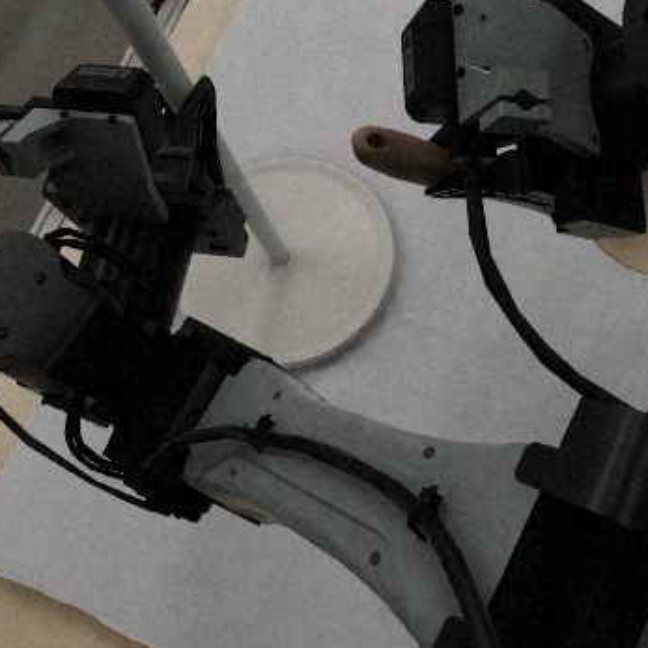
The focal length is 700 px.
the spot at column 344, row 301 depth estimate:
25 inches
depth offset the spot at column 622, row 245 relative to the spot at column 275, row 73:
-9 inches
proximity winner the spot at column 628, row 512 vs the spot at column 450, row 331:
The spot at column 628, row 512
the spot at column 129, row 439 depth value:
14 inches
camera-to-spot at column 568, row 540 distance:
7 inches
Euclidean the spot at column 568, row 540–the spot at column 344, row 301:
18 inches
